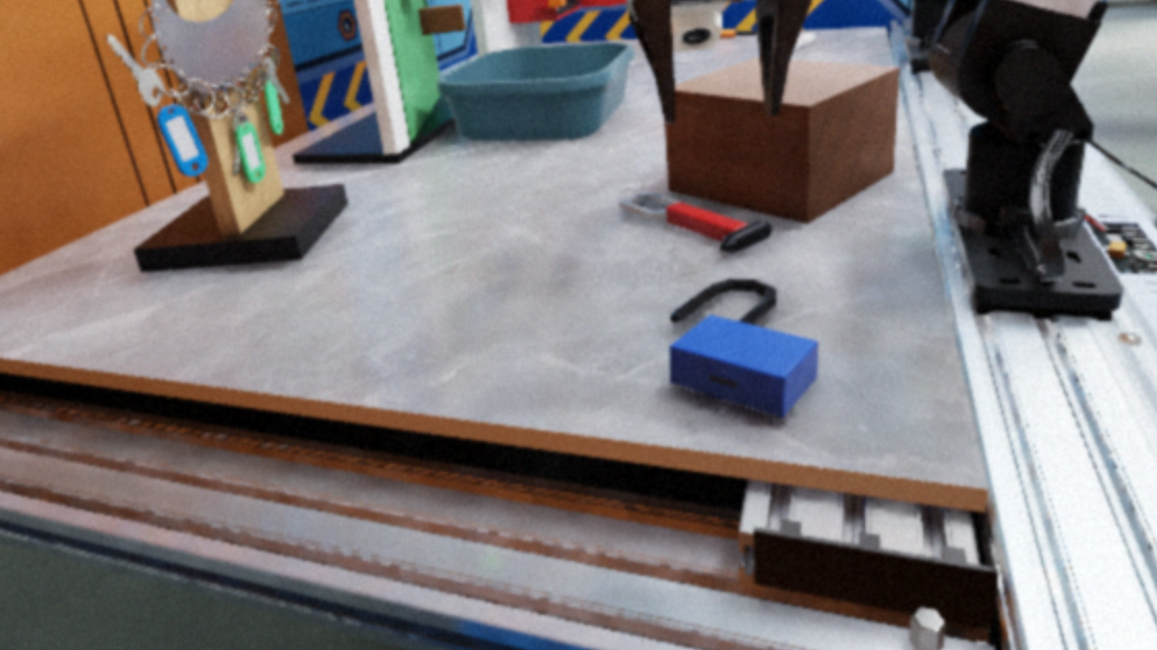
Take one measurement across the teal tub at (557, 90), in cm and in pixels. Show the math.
Real size ≈ 22.0 cm
Edge pixels: (438, 92), (624, 92)
Size in pixels = 624 − 438 = 186 px
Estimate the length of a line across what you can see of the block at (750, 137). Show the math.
Real size ≈ 18.5 cm
Edge pixels: (664, 133), (894, 146)
Size in pixels = √((894 − 664)² + (146 − 133)²) = 230 px
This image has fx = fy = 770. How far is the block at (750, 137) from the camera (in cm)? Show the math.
Depth = focal length × real size / size in pixels = 770 × 18.5 / 230 = 61.9 cm
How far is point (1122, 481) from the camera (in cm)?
30.6
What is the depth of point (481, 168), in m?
0.768
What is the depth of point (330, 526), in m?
0.386
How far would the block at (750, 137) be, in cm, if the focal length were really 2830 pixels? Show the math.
Depth = focal length × real size / size in pixels = 2830 × 18.5 / 230 = 227.6 cm
